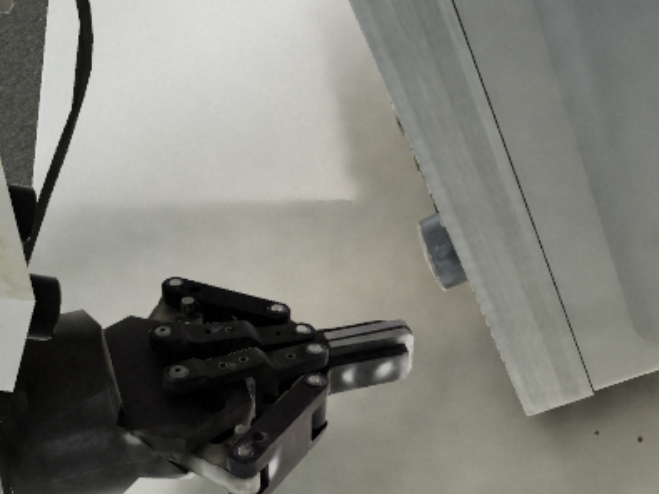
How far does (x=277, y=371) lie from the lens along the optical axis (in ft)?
1.503

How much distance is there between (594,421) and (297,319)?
0.557ft

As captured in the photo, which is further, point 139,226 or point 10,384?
point 139,226

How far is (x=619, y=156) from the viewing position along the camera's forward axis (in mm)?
398

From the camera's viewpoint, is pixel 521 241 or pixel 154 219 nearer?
pixel 521 241

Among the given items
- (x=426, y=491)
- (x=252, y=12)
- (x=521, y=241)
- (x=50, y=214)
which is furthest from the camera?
(x=252, y=12)

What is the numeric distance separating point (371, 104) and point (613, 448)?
0.295 meters

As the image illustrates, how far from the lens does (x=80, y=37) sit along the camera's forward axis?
1.588ft

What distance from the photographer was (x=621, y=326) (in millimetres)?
457

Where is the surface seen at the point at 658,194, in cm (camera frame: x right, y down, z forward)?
(11.3, -1.8, 41.1)

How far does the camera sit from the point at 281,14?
823 millimetres

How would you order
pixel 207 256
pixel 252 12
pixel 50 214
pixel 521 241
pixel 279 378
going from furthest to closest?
pixel 252 12 → pixel 50 214 → pixel 207 256 → pixel 279 378 → pixel 521 241

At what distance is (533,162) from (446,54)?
0.056m

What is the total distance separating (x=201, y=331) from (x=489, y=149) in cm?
14.5

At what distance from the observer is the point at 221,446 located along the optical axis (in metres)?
0.432

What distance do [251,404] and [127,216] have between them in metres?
0.299

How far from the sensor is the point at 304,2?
82.2cm

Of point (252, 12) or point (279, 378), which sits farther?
point (252, 12)

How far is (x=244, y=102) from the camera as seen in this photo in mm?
763

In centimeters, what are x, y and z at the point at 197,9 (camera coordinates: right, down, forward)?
(-9.9, -17.8, 87.4)

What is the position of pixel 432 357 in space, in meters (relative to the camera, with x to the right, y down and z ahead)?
(0.048, 0.052, 0.553)

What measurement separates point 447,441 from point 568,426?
0.052 metres

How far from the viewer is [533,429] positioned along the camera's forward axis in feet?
1.658
